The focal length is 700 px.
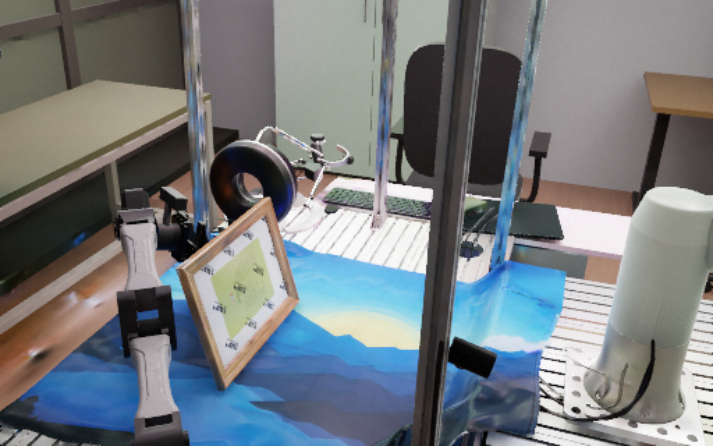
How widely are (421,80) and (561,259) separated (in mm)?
968

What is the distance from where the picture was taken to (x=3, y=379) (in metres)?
2.492

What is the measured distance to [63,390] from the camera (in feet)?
4.355

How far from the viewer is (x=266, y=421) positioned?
1265mm

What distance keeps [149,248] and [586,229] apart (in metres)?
1.318

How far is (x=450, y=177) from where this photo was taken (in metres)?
0.704

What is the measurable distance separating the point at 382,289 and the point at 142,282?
647 millimetres

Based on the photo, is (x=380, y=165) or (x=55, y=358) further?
(x=55, y=358)

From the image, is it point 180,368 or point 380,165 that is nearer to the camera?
point 180,368

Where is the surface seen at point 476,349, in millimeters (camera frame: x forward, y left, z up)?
(821, -141, -147)

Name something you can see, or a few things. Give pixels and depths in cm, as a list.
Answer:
- keyboard (339,198): 217.3 cm

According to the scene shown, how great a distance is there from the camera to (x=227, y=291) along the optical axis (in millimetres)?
1383

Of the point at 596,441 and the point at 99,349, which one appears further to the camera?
the point at 99,349

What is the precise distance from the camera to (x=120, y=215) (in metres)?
1.355

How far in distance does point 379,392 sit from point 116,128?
1.842 metres

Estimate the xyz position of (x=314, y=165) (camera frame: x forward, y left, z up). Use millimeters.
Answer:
(2096, 127, 172)

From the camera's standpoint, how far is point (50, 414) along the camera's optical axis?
4.158 ft

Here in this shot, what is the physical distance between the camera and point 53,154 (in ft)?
8.119
